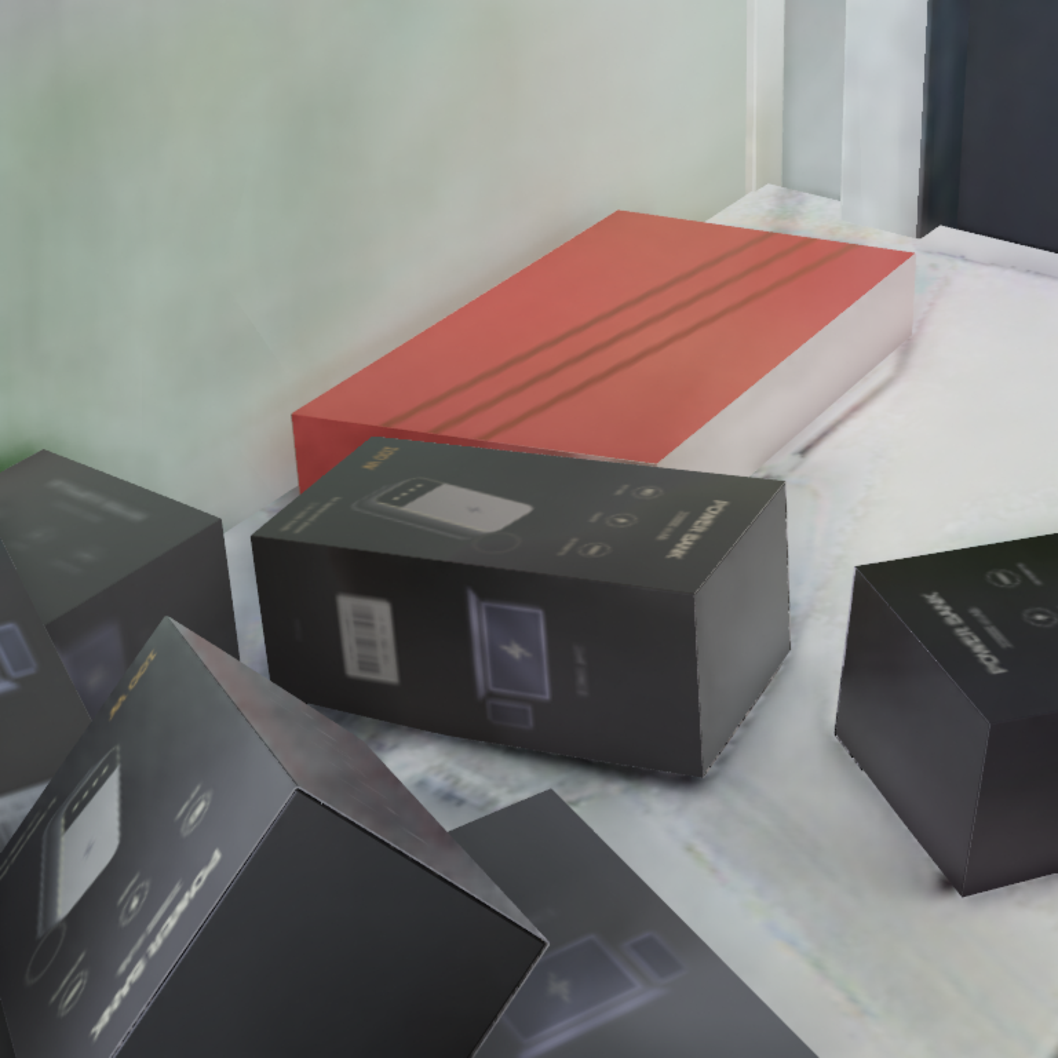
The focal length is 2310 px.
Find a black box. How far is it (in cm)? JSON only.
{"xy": [387, 601], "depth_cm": 85.7}
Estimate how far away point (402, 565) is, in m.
0.847
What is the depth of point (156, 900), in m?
0.547
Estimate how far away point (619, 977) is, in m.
0.607
